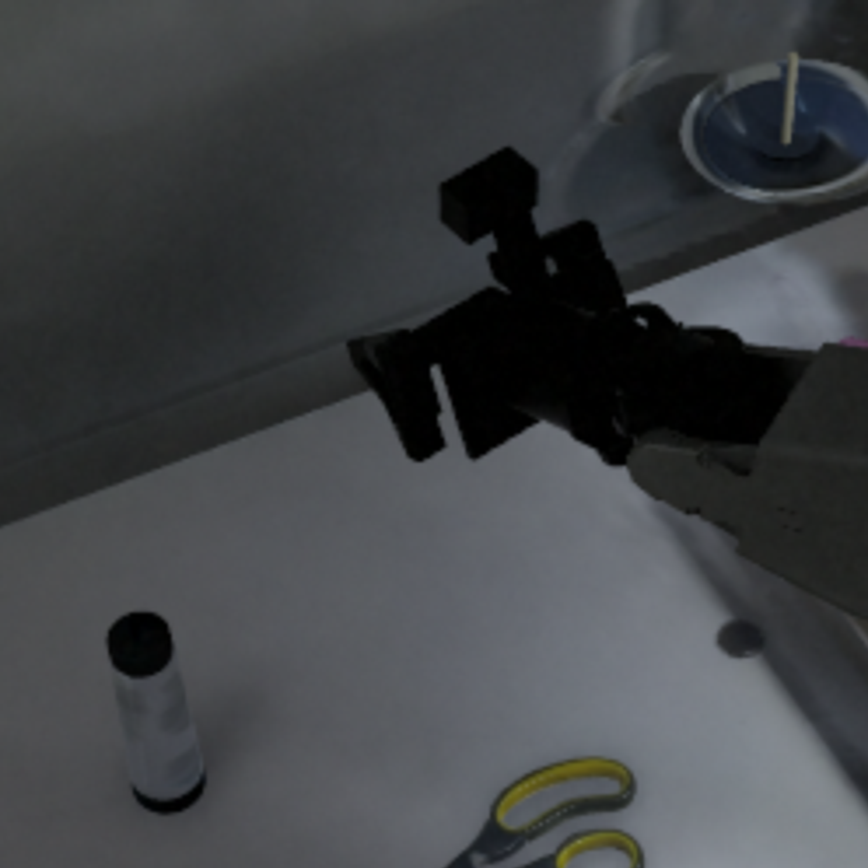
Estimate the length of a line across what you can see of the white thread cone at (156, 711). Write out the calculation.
Actual span ≈ 3.9 cm
Endpoints: (119, 720), (188, 704)
Apparent span = sqrt((188 - 119)^2 + (720 - 704)^2) = 71 px
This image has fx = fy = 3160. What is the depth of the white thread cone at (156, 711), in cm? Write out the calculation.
Distance = focal length * actual span / apparent span = 3160 * 3.9 / 71 = 173.6 cm
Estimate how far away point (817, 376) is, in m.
1.409
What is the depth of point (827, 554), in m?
1.389
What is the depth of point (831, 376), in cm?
140.7
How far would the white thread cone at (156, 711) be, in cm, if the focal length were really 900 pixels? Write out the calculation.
Distance = focal length * actual span / apparent span = 900 * 3.9 / 71 = 49.4 cm
